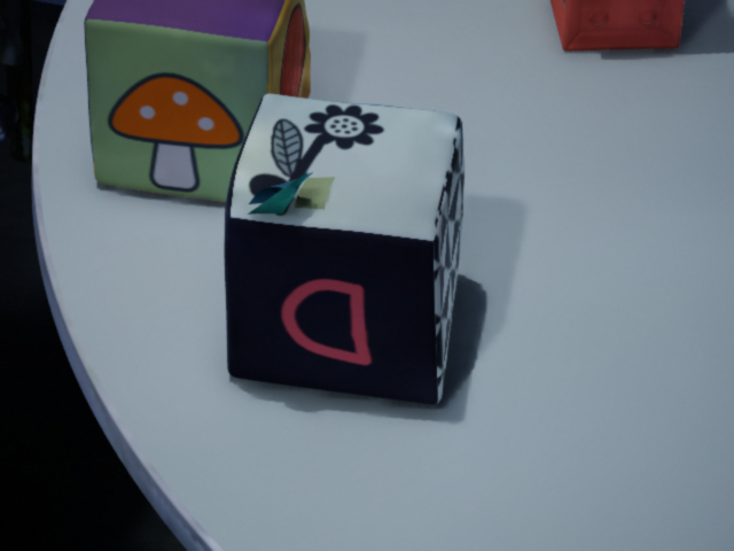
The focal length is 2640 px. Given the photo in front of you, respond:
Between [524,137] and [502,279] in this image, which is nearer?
[502,279]

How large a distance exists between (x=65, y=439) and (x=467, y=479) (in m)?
1.16

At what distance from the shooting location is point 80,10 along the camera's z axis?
1.21 metres

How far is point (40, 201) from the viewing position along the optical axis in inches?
43.05

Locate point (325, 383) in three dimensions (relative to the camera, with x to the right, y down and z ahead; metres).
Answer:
(-0.016, 0.041, 0.993)

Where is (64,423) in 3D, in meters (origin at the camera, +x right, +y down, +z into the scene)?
(-0.241, 0.117, 2.103)

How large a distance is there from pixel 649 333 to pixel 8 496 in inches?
42.65

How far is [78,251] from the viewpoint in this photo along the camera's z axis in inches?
42.00

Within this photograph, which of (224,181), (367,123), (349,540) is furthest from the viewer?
(224,181)

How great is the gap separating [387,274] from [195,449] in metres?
0.10

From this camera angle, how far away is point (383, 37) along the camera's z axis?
3.926 feet

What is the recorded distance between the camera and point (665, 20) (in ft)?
3.89

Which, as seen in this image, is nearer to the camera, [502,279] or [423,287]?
[423,287]

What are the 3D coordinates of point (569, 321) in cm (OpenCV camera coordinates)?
(8.0, 1.8, 103.8)

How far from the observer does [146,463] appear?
0.97m

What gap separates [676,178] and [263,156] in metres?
0.21

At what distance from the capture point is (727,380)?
101.1 centimetres

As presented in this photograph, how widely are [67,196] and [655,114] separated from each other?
10.21 inches

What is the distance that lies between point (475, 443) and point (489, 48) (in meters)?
0.27

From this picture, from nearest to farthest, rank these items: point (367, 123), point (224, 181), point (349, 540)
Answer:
point (349, 540), point (367, 123), point (224, 181)

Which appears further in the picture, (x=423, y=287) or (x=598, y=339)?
(x=598, y=339)

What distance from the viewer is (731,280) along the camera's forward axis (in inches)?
41.75

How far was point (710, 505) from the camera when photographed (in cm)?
95.6
